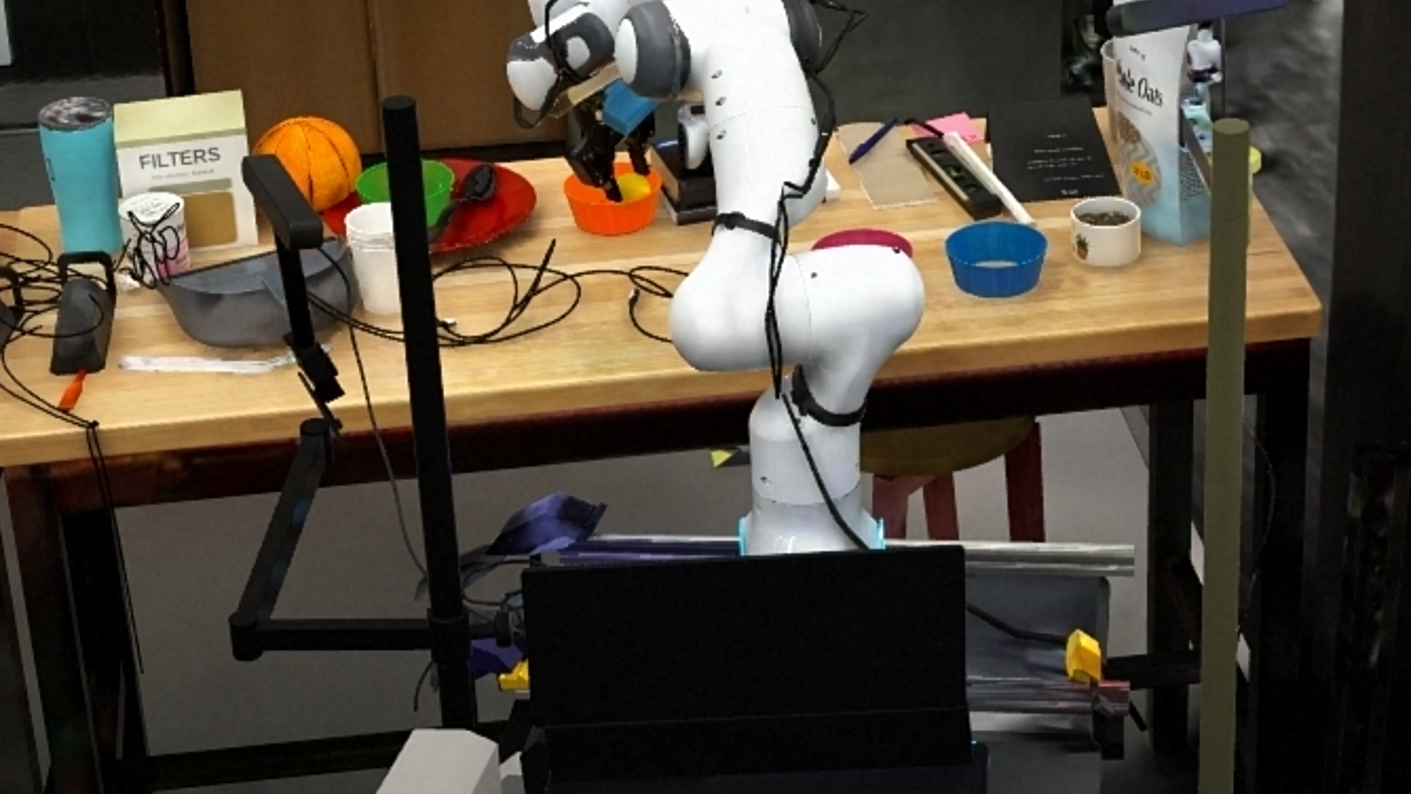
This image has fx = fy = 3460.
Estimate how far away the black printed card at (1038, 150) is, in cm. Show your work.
True span: about 14.6 cm
Opposite edges: (986, 154), (1105, 145)
Apparent span = sqrt((1105 - 986)^2 + (154 - 145)^2) = 119 px
Depth = focal length * true span / apparent span = 3460 * 14.6 / 119 = 424.5 cm
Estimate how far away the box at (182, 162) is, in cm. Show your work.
True span: about 19.1 cm
Opposite edges: (175, 97), (194, 253)
Apparent span = sqrt((194 - 175)^2 + (253 - 97)^2) = 157 px
Depth = focal length * true span / apparent span = 3460 * 19.1 / 157 = 420.9 cm
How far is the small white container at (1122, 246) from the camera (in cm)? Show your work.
True span: about 7.9 cm
Opposite edges: (1071, 232), (1140, 232)
Apparent span = 1140 - 1071 = 69 px
Depth = focal length * true span / apparent span = 3460 * 7.9 / 69 = 396.1 cm
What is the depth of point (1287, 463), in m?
4.028
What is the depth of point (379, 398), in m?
3.844
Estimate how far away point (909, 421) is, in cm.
394.6
